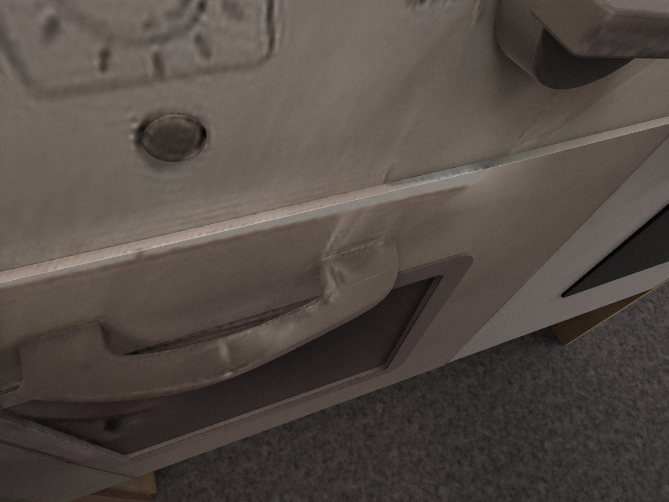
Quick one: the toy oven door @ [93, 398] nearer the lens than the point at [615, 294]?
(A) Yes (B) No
(A) Yes
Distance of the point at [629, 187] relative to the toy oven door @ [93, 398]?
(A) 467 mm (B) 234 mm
(B) 234 mm
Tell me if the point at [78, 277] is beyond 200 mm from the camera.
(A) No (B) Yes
(A) No
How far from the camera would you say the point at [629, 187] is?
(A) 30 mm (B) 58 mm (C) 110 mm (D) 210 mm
(D) 210 mm
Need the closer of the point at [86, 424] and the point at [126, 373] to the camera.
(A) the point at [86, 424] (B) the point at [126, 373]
(B) the point at [126, 373]
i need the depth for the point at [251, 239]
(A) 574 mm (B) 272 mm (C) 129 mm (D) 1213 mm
(C) 129 mm
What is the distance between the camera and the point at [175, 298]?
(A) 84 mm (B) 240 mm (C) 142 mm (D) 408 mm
(C) 142 mm
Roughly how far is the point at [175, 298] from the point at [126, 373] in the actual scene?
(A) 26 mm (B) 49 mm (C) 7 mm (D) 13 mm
(A) 26 mm
